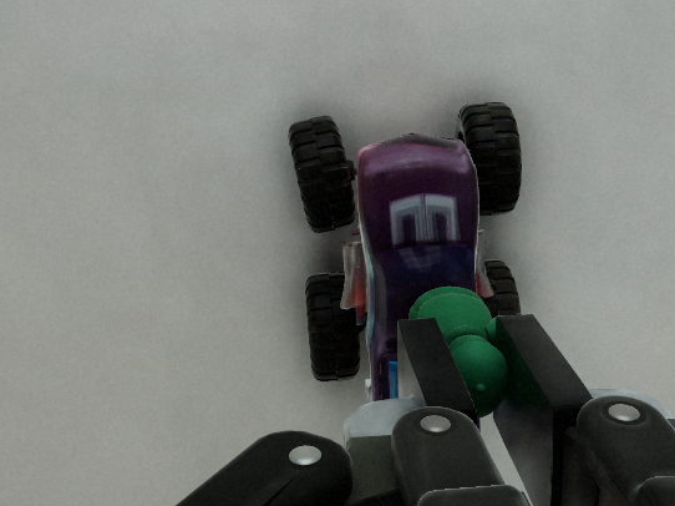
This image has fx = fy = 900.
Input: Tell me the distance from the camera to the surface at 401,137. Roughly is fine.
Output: About 20 centimeters
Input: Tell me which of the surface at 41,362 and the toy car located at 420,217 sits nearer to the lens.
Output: The toy car located at 420,217
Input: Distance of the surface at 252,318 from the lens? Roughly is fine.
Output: About 24 centimeters
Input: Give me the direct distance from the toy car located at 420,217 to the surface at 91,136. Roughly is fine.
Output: About 9 centimeters
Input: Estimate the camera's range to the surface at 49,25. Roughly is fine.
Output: About 22 centimeters
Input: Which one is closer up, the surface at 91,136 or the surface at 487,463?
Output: The surface at 487,463
